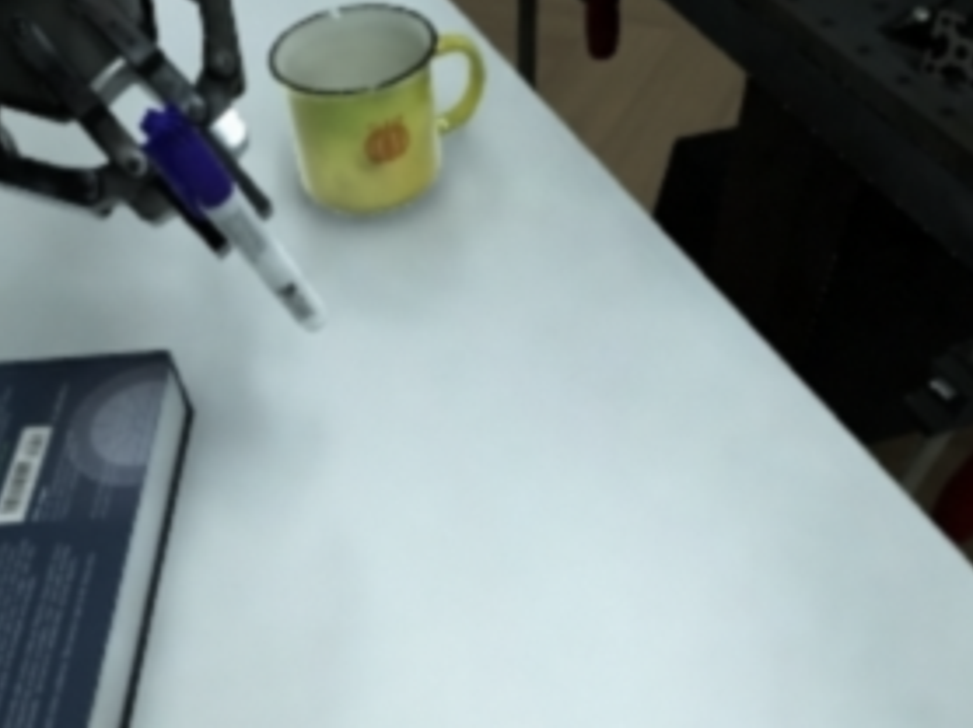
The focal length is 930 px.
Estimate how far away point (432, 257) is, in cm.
54.4
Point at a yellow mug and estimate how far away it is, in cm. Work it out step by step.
Location: (386, 99)
Opposite edges: (358, 3), (415, 198)
Apparent size = sqrt((415 - 358)^2 + (198 - 3)^2) = 203 px
Actual size ≈ 11.9 cm
Depth = focal length * actual size / apparent size = 930 * 11.9 / 203 = 54.5 cm
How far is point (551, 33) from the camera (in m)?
2.04
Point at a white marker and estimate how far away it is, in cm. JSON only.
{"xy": [239, 222], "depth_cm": 34.0}
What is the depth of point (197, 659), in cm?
40.3
